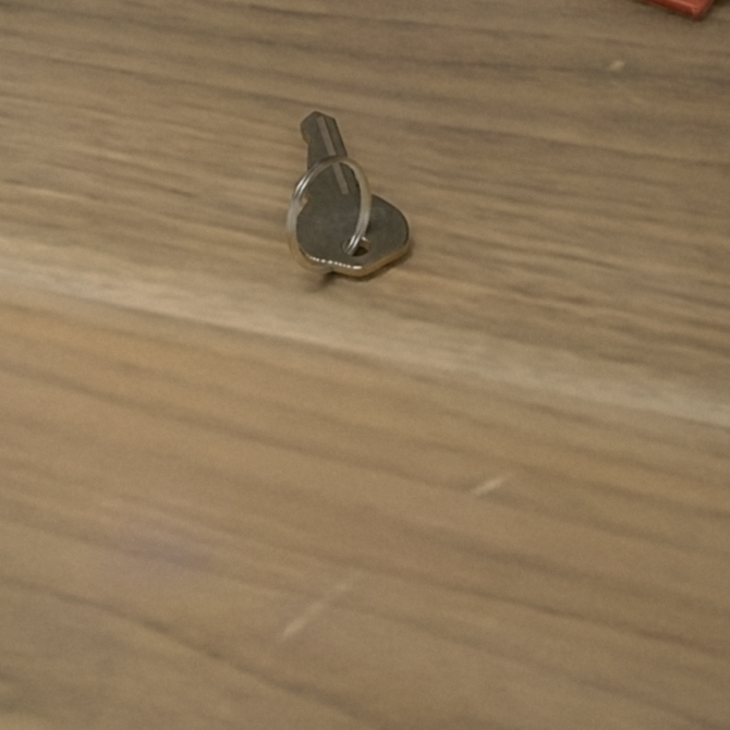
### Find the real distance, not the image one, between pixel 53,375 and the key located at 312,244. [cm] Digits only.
4.7

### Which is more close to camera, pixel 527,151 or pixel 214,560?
pixel 214,560

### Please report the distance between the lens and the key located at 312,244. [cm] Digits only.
37.6

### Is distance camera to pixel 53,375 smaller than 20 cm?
nope

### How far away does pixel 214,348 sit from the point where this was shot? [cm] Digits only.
36.4

